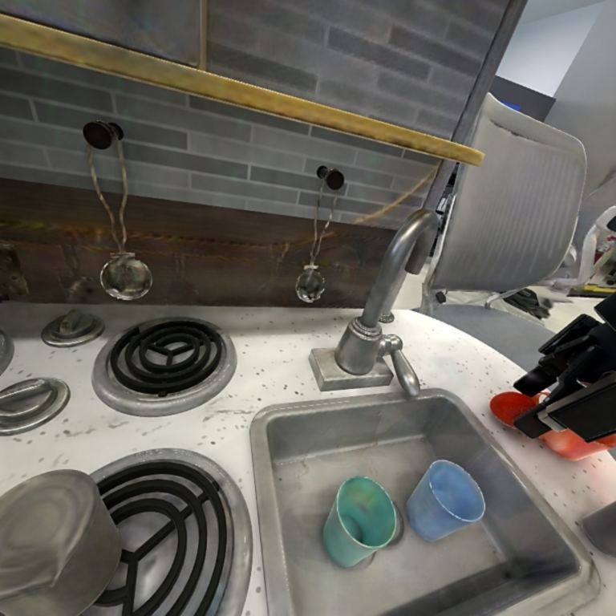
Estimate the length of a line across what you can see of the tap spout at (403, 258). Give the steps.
Physical size ≈ 12.6 cm
Opposite edges: (370, 327), (429, 208)
Size in pixels = √((429 - 370)² + (327 - 208)²) = 133 px
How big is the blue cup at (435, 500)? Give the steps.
Physical size ≈ 7.6 cm
Opposite edges: (406, 515), (475, 481)
Size in pixels = √((475 - 406)² + (515 - 481)²) = 77 px
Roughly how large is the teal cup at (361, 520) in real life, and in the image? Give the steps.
Physical size ≈ 7.3 cm
Opposite edges: (344, 566), (377, 483)
Size in pixels = √((377 - 344)² + (566 - 483)²) = 89 px
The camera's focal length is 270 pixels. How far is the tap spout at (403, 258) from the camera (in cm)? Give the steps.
Depth = focal length · physical size / size in pixels = 270 · 12.6 / 133 = 25.6 cm
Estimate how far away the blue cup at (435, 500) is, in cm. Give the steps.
Depth = focal length · physical size / size in pixels = 270 · 7.6 / 77 = 26.6 cm
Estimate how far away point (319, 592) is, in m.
0.216
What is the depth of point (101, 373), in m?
0.249
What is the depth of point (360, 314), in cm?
44.9
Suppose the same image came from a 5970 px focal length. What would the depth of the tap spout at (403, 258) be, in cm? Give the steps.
Depth = focal length · physical size / size in pixels = 5970 · 12.6 / 133 = 565.6 cm
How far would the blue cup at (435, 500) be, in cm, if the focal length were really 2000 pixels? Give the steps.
Depth = focal length · physical size / size in pixels = 2000 · 7.6 / 77 = 197.4 cm
